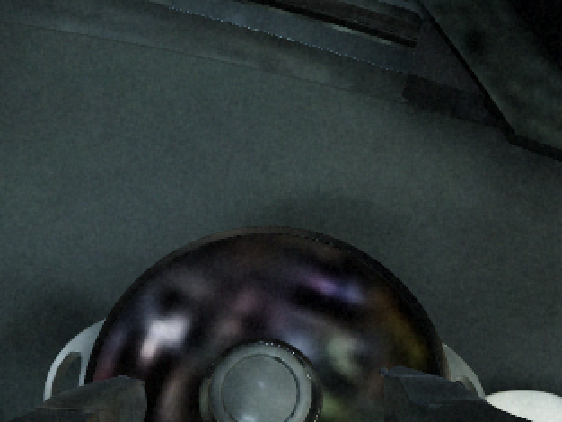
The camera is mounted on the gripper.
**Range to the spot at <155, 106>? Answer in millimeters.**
roughly 312 mm

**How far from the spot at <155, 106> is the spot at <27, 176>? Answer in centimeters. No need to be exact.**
roughly 7 cm

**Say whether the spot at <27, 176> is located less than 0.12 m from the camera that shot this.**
no

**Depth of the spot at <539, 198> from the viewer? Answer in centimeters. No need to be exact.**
roughly 30 cm

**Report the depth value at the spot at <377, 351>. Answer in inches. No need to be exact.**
roughly 8 in

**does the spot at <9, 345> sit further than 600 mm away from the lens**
no

